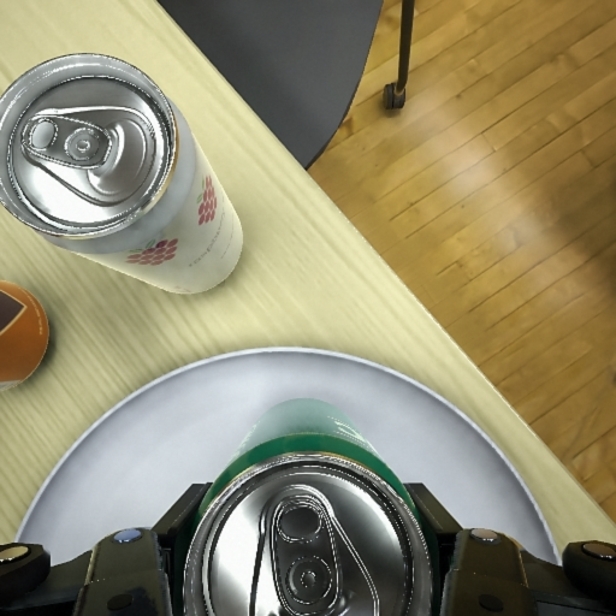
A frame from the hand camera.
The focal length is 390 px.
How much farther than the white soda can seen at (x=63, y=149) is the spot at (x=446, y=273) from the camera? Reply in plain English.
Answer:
The spot at (x=446, y=273) is farther by 82.7 cm.
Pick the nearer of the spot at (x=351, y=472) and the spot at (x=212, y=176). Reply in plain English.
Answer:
The spot at (x=351, y=472), it seems.
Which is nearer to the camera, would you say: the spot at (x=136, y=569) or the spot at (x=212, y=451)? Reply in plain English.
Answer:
The spot at (x=136, y=569) is closer to the camera.
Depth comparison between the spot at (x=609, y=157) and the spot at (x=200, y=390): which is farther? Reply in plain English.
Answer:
The spot at (x=609, y=157), it's more distant.
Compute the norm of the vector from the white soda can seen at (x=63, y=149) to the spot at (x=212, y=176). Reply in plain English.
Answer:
My estimate is 4.7 cm.
